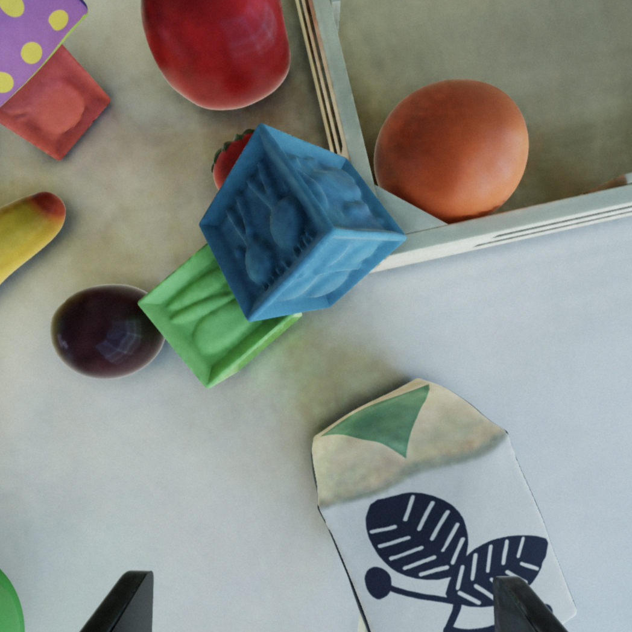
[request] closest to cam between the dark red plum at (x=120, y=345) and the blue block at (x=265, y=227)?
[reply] Between the dark red plum at (x=120, y=345) and the blue block at (x=265, y=227), the lens is nearest to the blue block.
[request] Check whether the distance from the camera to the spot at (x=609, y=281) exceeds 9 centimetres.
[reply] Yep.
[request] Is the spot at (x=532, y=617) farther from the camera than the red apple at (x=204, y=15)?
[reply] Nope.
